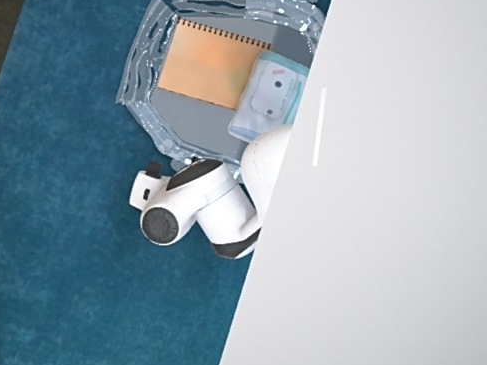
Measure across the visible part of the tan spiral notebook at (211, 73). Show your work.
Actual size: about 14.7 cm
Edge pixels: (204, 101), (224, 32)
Apparent size = sqrt((224 - 204)^2 + (101 - 32)^2) = 72 px
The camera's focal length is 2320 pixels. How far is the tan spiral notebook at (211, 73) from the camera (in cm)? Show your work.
Distance from the camera = focal length * actual size / apparent size = 2320 * 14.7 / 72 = 473.7 cm
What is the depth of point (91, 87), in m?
4.497
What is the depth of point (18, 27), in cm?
454.0
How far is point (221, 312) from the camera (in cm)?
435.0
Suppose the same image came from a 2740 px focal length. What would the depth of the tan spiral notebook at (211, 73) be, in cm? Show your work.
Distance from the camera = focal length * actual size / apparent size = 2740 * 14.7 / 72 = 559.4 cm
